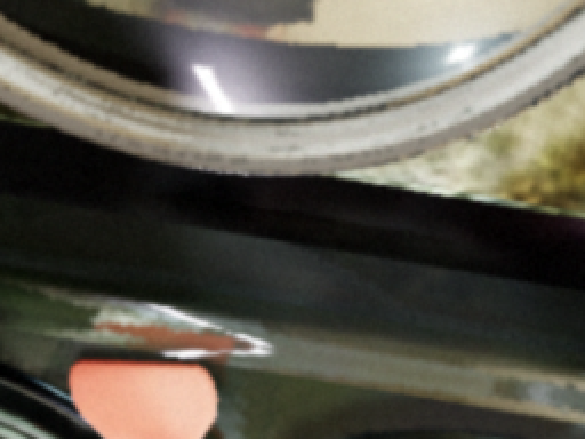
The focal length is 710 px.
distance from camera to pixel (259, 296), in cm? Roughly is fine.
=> 23 cm.
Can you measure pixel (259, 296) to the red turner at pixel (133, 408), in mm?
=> 77 mm.
